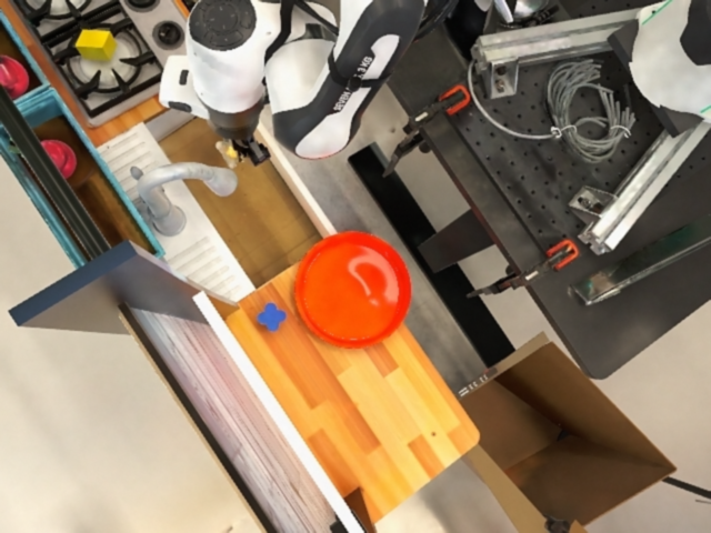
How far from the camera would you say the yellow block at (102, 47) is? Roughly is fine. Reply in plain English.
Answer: That's 3 ft.
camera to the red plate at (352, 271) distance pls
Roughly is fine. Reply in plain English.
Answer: About 3 ft from the camera.
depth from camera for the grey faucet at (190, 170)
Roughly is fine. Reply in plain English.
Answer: Somewhere near 2 ft.
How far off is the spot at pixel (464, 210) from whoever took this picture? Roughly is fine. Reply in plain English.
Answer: Approximately 5 ft.
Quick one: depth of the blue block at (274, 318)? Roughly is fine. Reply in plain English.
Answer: Its depth is about 3 ft.
